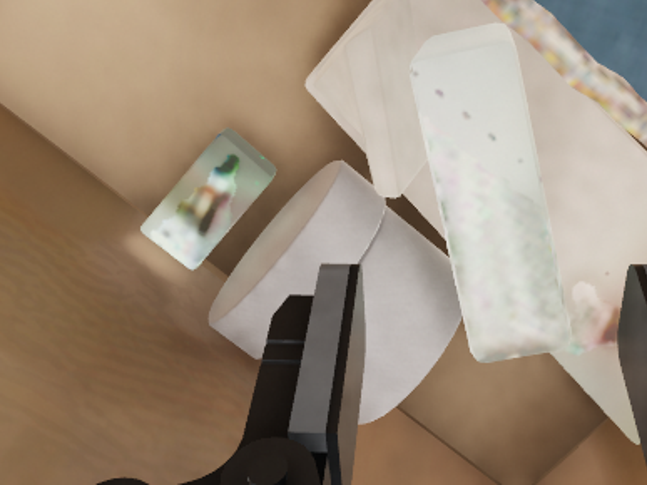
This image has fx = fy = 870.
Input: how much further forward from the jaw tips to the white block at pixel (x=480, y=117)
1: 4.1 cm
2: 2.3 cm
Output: 1: 4.1 cm
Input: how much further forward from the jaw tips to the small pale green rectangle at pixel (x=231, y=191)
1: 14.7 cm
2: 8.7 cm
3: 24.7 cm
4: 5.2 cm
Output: 2: 8.7 cm
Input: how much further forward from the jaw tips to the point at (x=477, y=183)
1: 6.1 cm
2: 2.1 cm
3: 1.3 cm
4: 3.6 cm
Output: 4: 3.6 cm
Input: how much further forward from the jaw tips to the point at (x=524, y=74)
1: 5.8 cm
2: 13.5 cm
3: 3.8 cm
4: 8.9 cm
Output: 4: 8.9 cm
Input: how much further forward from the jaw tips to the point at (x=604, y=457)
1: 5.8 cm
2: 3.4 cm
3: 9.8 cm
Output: 1: 5.8 cm
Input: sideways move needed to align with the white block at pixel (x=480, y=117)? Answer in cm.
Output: Left by 0.1 cm.
